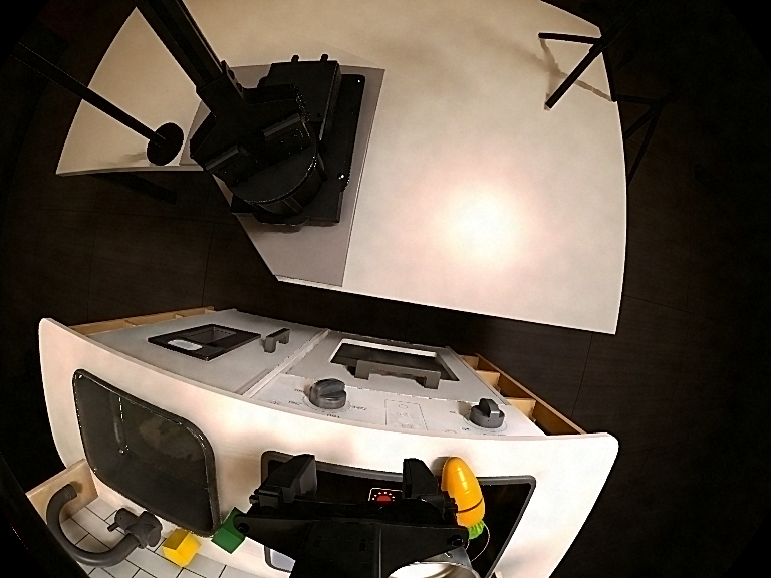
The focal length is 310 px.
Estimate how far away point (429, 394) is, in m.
0.388
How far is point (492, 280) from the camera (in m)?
0.366
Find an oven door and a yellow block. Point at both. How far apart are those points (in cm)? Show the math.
Oven door: at (362, 371), depth ≈ 41.2 cm
Yellow block: at (184, 547), depth ≈ 21.8 cm
Difference in the image plane ≈ 29.5 cm
Depth difference = 41.2 − 21.8 = 19.4 cm
Straight-line distance = √(difference in the image plane² + depth difference²) = √(29.5² + 19.4²) = 35.3 cm
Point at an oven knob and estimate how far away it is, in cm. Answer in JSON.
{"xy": [323, 391], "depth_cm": 29.6}
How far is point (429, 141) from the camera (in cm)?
36.2
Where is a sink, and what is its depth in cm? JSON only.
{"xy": [145, 461], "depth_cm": 30.0}
